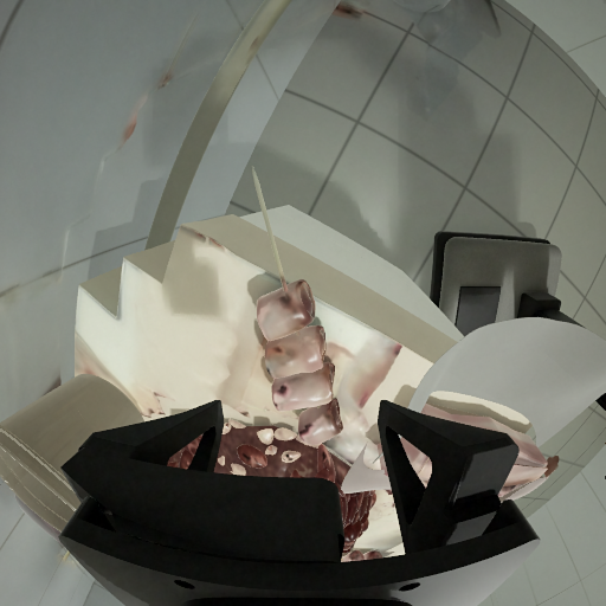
Input: Is the point at [287, 316] to the gripper's left or to its right?
Output: left
Input: How far must you still advance to be level with the meat skewer at pixel [288, 353]? In centimeters, please. Round it.
Output: 8
Input: lateral offset of the meat skewer at pixel [288, 353] from the gripper fingers? In centimeters, please. Round it.
Output: left by 1
Input: closest to fingertips? the point at [295, 318] / the point at [303, 425]
Output: point at [295, 318]
Input: How far forward along the tool axis does the point at [287, 316] sit relative to the gripper's fingertips? In centimeters, please. Round it.
Output: 8
